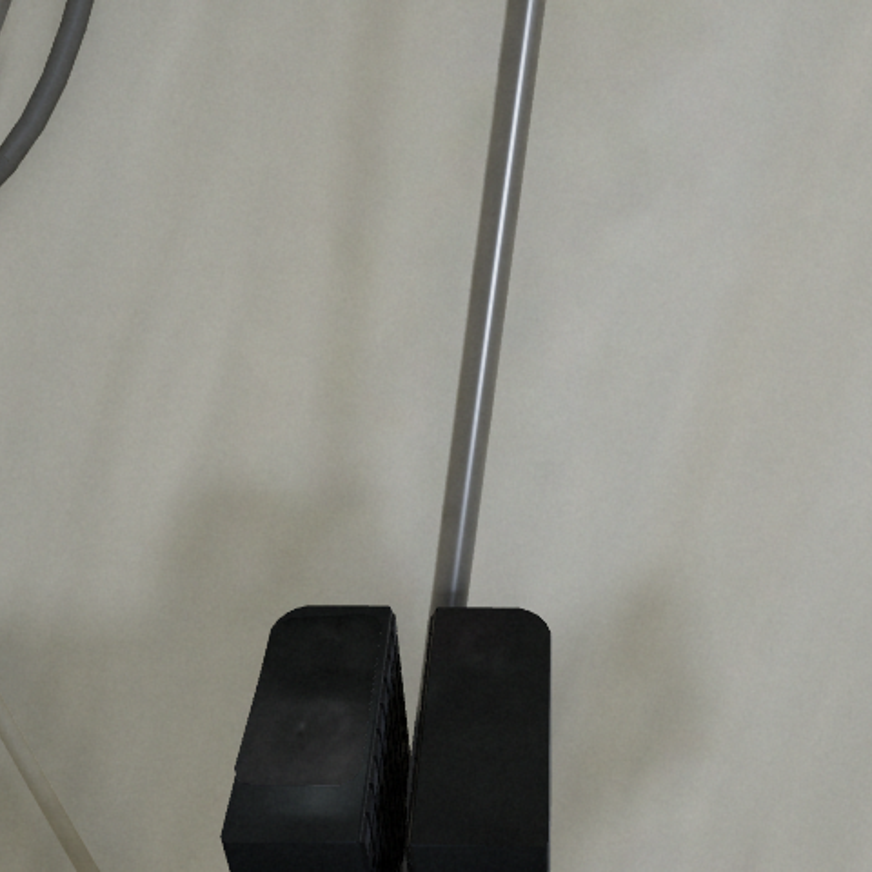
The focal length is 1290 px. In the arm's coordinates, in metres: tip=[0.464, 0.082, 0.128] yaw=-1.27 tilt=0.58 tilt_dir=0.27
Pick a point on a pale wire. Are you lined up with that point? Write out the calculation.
Pale wire: at (62, 822)
Going straight down, the gripper lands at: (454, 560)
Gap right in the picture ≈ -0.039 m
Gap up in the picture ≈ -0.025 m
Picture right, in the arm's axes = (cos(yaw), sin(yaw)) = (cos(-1.27), sin(-1.27)) = (0.296, -0.955)
Picture up, in the arm's axes = (-sin(yaw), cos(yaw)) = (0.955, 0.296)
Move = gap right * picture right + gap up * picture up = -0.039 * (0.296, -0.955) + (-0.025) * (0.955, 0.296) = (-0.035, 0.030) m
Target = tip + move = (0.464, 0.082) + (-0.035, 0.030) = (0.429, 0.112) m
Length of the move = sqrt((-0.035)^2 + 0.030^2) = 0.046 m
Lined up (within 0.02 m)? 0.046 >= 0.02, so no
